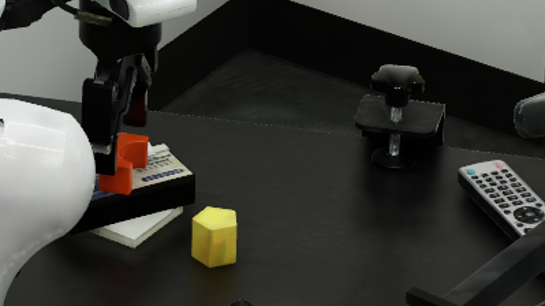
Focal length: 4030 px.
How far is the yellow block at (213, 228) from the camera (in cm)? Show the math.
True size: about 5.4 cm
Endpoints: (213, 207), (213, 267)
Apparent size = 267 - 207 = 60 px
Distance from the camera = focal length * true size / apparent size = 4030 * 5.4 / 60 = 362.7 cm
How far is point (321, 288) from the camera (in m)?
3.58
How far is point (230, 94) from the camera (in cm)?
561.4
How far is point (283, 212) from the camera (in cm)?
370.2
